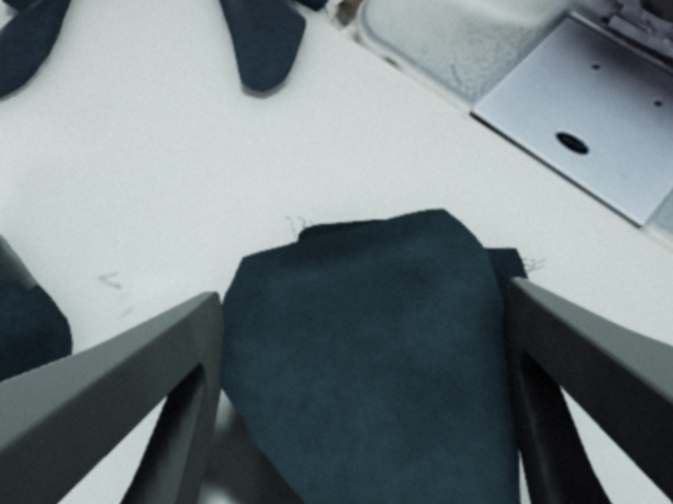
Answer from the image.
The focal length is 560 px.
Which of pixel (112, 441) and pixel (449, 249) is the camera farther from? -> pixel (449, 249)
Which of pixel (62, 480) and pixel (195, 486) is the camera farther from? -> pixel (195, 486)
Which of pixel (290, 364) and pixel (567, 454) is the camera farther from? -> pixel (290, 364)
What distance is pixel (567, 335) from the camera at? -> ~7.3 cm
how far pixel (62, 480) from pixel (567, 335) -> ~6.1 cm
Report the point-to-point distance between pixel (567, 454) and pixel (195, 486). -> ~6.1 cm
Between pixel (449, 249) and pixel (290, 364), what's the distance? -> ~4.0 cm
